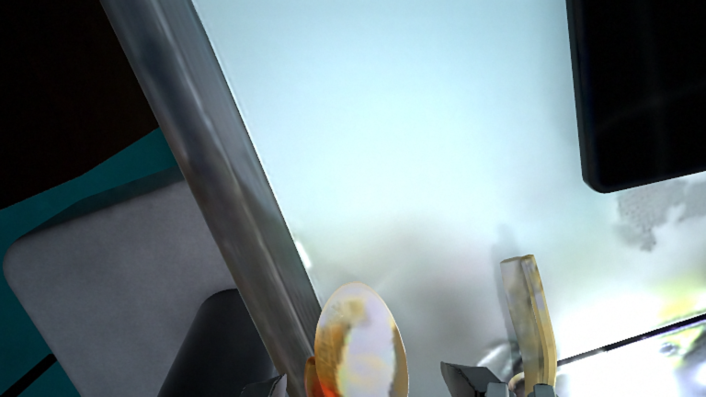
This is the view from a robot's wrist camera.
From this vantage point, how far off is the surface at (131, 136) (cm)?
That's 56.6 centimeters.
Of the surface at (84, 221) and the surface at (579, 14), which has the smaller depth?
I'd say the surface at (579, 14).
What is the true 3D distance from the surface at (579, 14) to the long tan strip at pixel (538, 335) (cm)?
Looks like 15.7 centimeters.
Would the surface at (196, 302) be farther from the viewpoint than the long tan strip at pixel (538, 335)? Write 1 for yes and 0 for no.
1
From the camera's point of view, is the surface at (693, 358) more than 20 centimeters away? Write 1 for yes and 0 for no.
1
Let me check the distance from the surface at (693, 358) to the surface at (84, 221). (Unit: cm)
Around 70.3 centimeters.
